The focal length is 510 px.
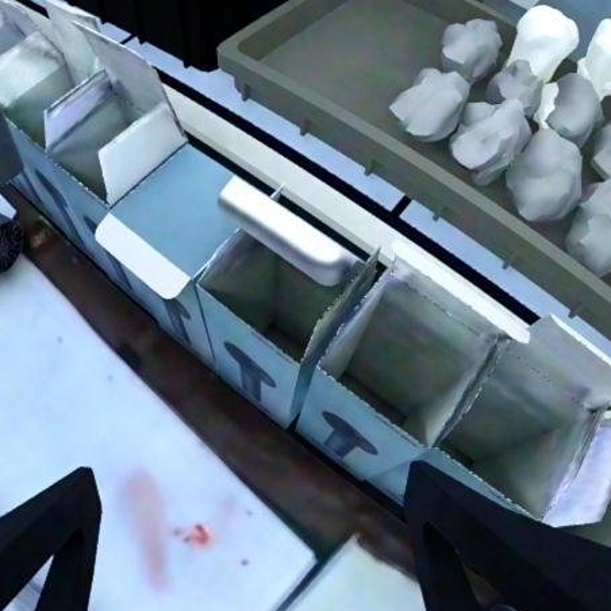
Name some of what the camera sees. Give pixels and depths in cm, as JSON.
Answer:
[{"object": "blue carton", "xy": [450, 330], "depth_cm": 27.4}]

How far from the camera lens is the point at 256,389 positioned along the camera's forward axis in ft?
1.177

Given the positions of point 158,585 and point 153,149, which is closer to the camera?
point 153,149

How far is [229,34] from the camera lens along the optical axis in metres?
0.528

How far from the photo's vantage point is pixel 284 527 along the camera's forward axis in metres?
0.361

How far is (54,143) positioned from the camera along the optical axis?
0.288m

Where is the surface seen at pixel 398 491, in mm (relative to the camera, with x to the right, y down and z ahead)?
(68, 136, 354)

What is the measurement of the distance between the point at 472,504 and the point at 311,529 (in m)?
0.314

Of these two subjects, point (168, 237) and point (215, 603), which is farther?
point (215, 603)

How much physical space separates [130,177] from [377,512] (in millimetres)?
300

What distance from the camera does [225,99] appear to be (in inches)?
21.09

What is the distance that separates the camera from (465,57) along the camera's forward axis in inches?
19.64

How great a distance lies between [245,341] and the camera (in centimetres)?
27.8

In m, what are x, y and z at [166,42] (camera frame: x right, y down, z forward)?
(-0.167, -0.320, 0.549)

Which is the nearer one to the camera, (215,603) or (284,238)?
(284,238)

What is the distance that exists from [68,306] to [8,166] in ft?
0.682

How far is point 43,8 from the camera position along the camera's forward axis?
60.9cm

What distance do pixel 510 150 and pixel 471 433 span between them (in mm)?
269
